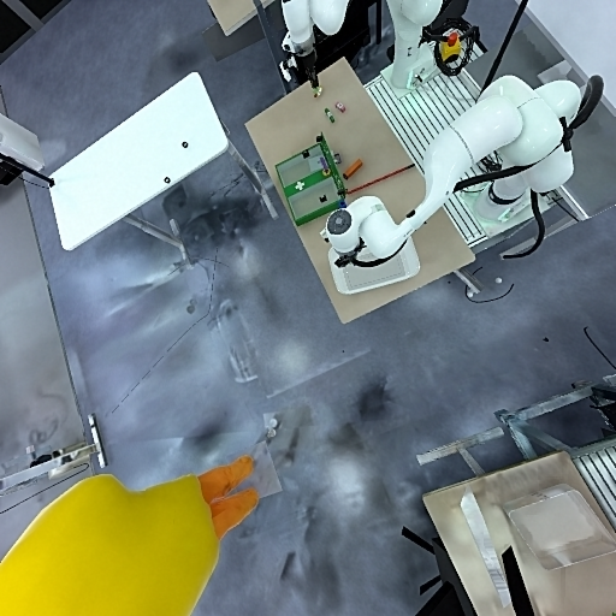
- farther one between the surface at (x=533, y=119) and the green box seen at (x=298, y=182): the green box seen at (x=298, y=182)
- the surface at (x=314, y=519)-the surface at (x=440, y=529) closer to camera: the surface at (x=440, y=529)
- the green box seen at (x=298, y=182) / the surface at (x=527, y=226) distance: 1.66 meters
